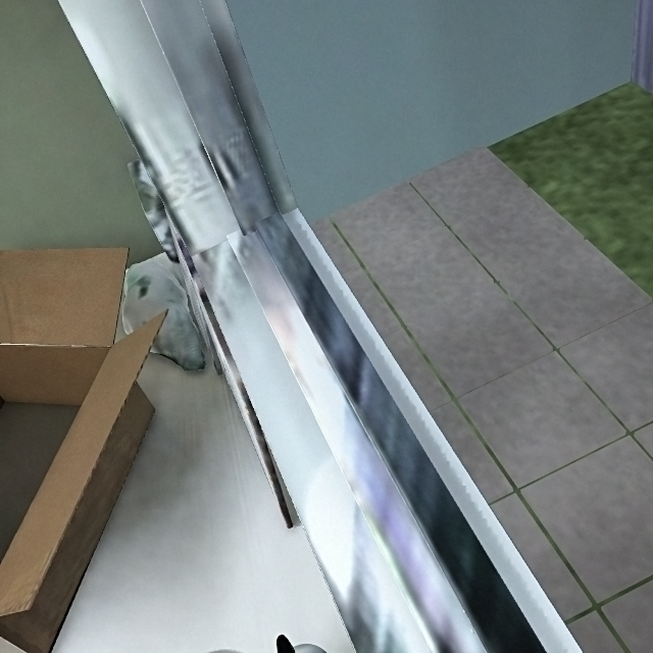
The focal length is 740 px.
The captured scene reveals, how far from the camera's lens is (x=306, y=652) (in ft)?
2.586

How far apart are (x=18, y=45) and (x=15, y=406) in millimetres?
605

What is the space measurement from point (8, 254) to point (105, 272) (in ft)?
0.642

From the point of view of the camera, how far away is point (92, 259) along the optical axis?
1.159m

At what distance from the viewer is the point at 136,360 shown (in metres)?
0.972

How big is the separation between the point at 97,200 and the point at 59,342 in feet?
1.174

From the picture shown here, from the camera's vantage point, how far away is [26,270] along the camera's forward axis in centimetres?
119.4

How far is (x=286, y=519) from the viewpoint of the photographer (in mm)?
1005

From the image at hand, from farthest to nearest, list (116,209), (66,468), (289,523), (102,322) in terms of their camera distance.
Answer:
1. (116,209)
2. (102,322)
3. (289,523)
4. (66,468)

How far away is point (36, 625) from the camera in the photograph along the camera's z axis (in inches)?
37.98

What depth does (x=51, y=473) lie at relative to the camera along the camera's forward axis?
3.148 ft

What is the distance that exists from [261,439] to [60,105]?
0.729 m

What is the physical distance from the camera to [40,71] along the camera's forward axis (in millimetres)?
1202

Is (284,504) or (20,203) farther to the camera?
(20,203)

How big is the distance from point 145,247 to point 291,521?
2.334 ft

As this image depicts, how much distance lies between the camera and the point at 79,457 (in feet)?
2.999

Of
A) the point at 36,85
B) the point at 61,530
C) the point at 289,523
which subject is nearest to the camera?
the point at 61,530

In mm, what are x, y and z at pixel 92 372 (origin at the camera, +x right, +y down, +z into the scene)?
(-372, 74, 1178)

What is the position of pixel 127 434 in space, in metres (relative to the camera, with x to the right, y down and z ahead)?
(-0.310, 0.167, 1.152)

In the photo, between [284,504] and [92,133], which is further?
[92,133]

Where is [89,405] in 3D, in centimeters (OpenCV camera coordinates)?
(-32.4, 10.8, 101.3)

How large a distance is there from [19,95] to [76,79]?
9.4 cm

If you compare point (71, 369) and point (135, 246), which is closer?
point (71, 369)
